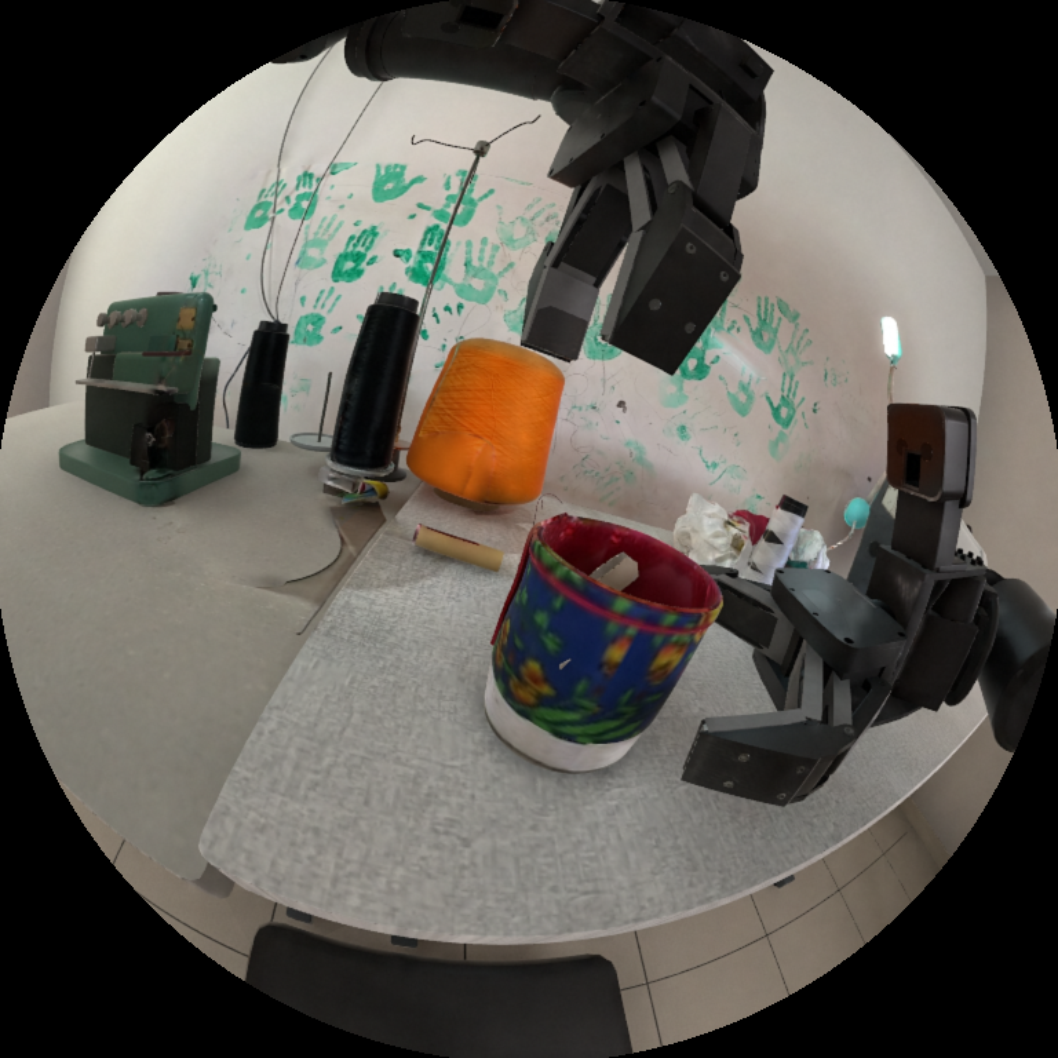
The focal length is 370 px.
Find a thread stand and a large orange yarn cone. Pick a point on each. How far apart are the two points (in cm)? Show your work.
Thread stand: pixel (398, 445), depth ≈ 46.2 cm
Large orange yarn cone: pixel (500, 433), depth ≈ 35.2 cm
Difference across the image ≈ 14.7 cm
Depth difference = 46.2 - 35.2 = 11.0 cm
Distance = √(difference across the image² + depth difference²) = √(14.7² + 11.0²) = 18.4 cm
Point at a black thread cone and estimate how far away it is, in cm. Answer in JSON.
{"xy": [266, 368], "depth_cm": 39.3}
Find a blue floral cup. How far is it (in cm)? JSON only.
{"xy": [591, 707], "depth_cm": 11.6}
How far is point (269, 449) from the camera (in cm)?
44.5
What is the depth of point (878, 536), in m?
0.27
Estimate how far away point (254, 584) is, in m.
0.20
